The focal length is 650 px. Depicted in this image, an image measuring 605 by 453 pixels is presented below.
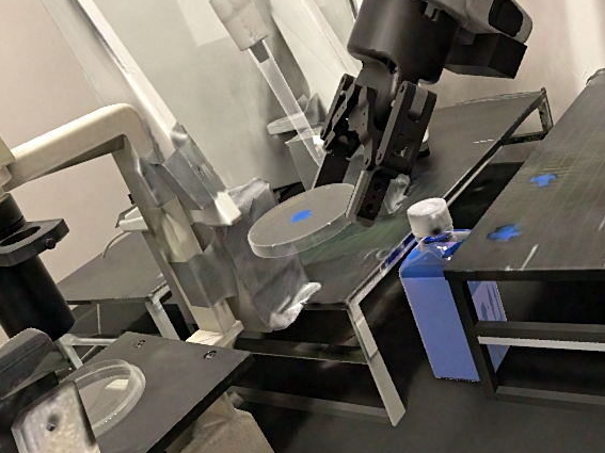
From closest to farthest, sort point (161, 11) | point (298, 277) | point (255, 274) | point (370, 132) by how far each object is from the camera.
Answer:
point (370, 132) → point (255, 274) → point (298, 277) → point (161, 11)

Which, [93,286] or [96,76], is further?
[93,286]

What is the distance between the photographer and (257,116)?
2.735ft

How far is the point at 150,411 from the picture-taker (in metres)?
0.495

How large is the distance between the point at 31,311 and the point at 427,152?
0.522m

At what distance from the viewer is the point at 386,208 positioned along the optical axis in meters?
0.751

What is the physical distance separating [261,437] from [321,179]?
0.774ft

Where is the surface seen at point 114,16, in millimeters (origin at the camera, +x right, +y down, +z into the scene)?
(-224, -251, 809)

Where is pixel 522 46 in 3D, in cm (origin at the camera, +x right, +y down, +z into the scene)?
(16.1, -13.2, 47.5)

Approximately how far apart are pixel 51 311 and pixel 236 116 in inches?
16.74

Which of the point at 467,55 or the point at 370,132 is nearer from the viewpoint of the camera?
the point at 370,132

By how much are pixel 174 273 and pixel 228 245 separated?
57mm

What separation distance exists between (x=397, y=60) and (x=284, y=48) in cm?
35.7

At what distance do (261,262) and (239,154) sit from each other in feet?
0.927

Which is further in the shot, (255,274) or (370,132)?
(255,274)

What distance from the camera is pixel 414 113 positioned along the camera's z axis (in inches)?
17.34

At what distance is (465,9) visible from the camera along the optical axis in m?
0.464

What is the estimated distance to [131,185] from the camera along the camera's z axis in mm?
556

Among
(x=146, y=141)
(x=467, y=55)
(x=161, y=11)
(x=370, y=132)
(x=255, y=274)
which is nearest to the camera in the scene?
(x=370, y=132)

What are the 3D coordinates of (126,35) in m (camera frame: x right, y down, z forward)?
(-0.212, -0.230, 0.815)

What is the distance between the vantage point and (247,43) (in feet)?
2.070

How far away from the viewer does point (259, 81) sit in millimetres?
815

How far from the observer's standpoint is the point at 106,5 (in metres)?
0.806
